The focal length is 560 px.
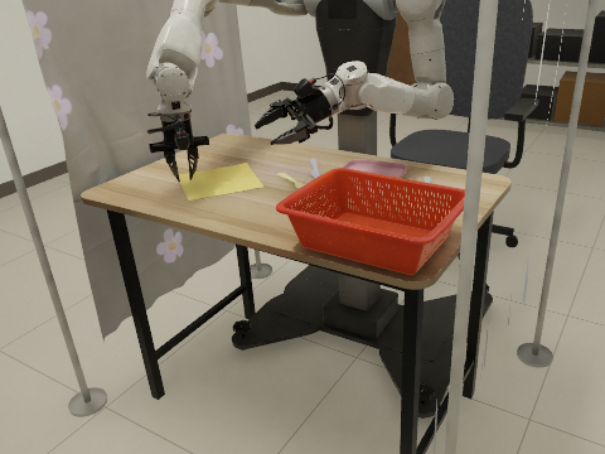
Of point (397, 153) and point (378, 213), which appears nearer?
point (378, 213)

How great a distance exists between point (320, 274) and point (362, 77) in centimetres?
119.8

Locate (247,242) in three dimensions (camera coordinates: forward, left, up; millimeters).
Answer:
(1246, 121, -35)

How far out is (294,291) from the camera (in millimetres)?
2282

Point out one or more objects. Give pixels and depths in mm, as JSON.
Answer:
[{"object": "red plastic basket", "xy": [322, 232], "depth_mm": 1125}, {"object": "yellow napkin", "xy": [243, 174], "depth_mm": 1589}]

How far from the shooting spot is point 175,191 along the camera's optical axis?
1.516 metres

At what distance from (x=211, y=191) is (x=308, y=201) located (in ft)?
1.238

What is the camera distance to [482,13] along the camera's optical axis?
0.690 m

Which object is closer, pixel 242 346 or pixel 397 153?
pixel 242 346

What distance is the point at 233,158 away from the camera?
1722 millimetres

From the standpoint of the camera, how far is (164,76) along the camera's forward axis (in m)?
1.318

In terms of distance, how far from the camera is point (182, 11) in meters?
1.413

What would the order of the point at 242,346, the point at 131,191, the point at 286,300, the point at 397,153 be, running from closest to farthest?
the point at 131,191 → the point at 242,346 → the point at 286,300 → the point at 397,153

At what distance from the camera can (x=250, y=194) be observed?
146.5 cm

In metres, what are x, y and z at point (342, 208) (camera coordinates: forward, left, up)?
(1.320, -0.094, 0.043)

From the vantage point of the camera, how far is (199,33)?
1.423 meters

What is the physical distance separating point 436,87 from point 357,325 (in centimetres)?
88.9

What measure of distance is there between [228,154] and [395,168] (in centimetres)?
52.8
